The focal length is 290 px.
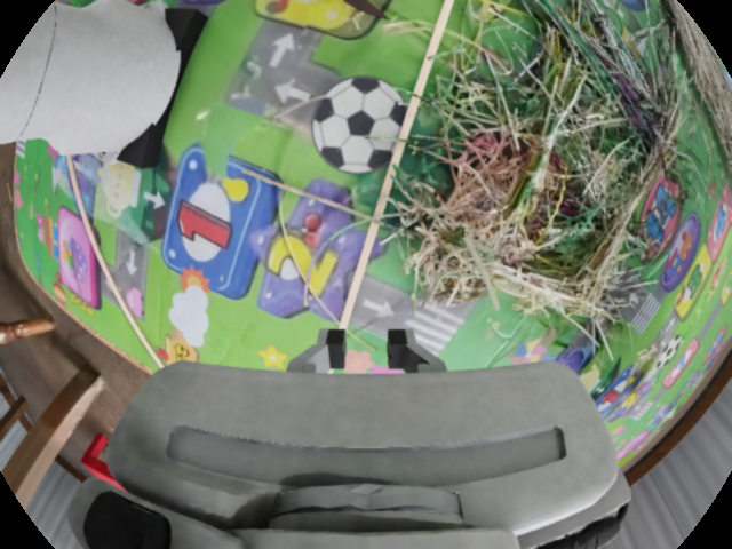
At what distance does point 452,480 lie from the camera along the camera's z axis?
2.73 inches

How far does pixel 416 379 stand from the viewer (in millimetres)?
110

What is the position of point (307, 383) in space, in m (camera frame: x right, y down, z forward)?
(-0.023, 0.043, 0.107)

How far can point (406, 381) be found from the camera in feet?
0.356

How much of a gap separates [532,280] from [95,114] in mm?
409

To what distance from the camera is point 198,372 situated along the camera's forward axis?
10.7 cm

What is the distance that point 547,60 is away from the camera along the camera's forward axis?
18.1 cm

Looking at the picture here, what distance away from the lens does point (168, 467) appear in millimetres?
61

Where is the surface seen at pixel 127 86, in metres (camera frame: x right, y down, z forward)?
(-0.196, -0.154, 0.139)

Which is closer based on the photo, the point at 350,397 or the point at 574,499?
the point at 574,499

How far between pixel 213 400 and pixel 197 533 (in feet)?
0.207

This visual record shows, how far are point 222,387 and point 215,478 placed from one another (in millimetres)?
43

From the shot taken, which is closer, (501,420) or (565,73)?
(501,420)

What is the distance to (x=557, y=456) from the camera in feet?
0.228

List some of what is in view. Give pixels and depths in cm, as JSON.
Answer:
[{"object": "pale wooden stick", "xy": [79, 193], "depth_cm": 23.9}, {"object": "long pale wooden strip", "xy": [368, 237], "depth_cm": 27.1}]

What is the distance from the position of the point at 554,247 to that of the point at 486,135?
0.423ft

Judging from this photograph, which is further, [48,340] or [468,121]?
[48,340]

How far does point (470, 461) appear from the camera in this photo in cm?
7.5
